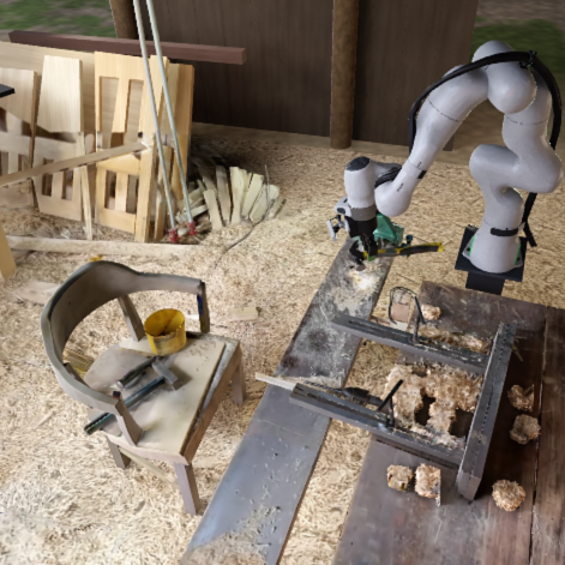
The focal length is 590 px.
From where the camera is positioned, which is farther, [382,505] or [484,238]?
[484,238]

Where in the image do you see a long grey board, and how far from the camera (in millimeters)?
(287,462), 1518 millimeters

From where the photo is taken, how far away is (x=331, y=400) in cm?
150.0

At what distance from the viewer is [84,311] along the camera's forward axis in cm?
196.6

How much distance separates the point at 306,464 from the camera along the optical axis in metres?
1.511

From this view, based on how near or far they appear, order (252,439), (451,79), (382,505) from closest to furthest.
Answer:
(382,505), (451,79), (252,439)

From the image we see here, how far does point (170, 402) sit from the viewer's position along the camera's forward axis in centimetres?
191.3

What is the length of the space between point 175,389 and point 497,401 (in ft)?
3.363

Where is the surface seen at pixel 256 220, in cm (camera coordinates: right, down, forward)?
(-14.5, -34.2, 322.1)

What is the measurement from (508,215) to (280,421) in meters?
0.904

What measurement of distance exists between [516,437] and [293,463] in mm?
550

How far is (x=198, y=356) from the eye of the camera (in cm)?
207.3

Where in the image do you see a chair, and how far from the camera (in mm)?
(179, 414), 1870 mm

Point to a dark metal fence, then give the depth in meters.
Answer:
(426, 437), 1.415 meters

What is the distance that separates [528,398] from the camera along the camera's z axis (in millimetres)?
1469

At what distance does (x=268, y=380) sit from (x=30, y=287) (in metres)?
1.845

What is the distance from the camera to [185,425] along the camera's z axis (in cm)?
183.4

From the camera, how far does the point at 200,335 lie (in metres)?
2.190

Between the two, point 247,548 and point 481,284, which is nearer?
point 247,548

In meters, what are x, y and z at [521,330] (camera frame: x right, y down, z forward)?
(0.688, 0.139, 1.704)

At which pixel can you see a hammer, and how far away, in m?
[160, 379], 1.952 m
